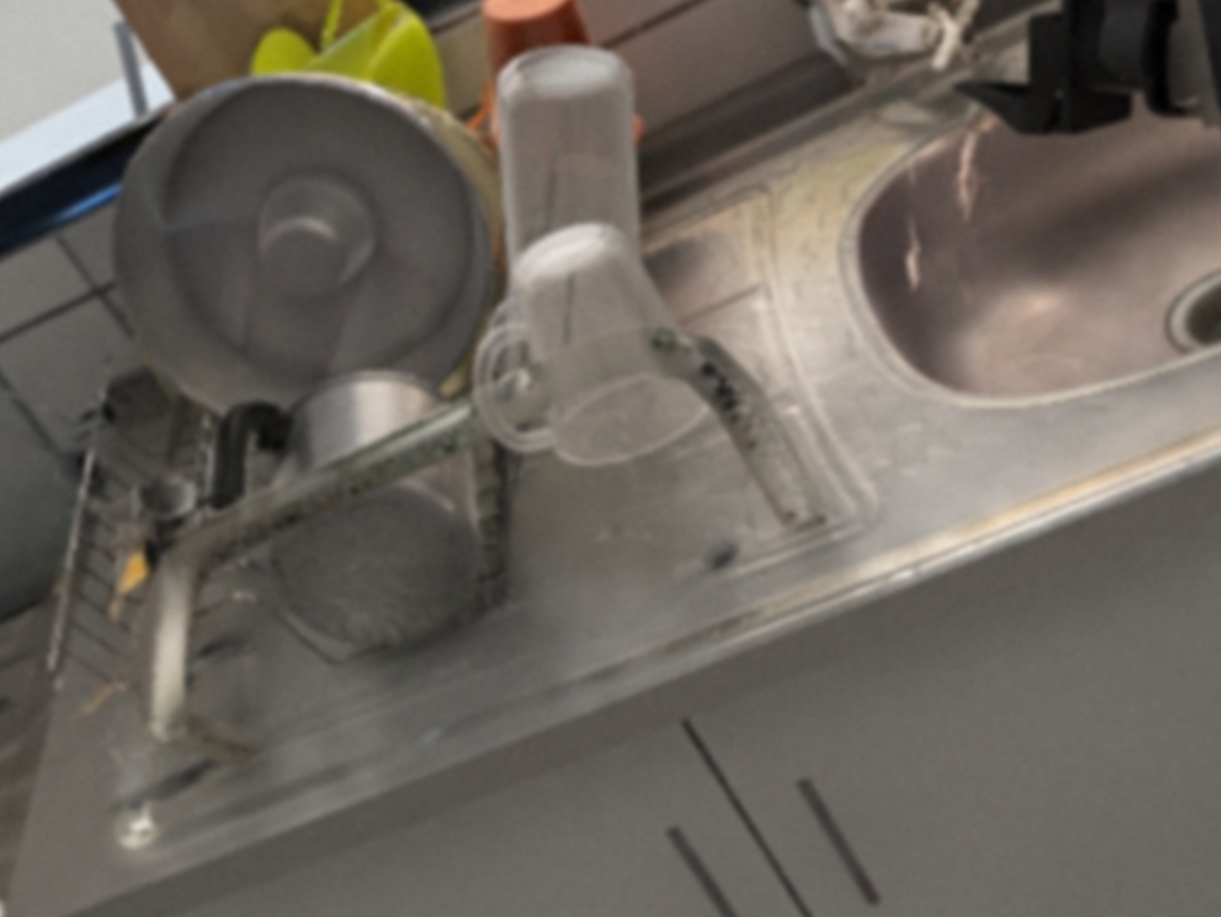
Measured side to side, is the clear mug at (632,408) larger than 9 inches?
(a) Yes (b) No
(b) No
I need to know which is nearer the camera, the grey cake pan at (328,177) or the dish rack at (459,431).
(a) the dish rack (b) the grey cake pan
(a) the dish rack
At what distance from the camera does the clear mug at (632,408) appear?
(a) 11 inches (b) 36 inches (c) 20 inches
(b) 36 inches
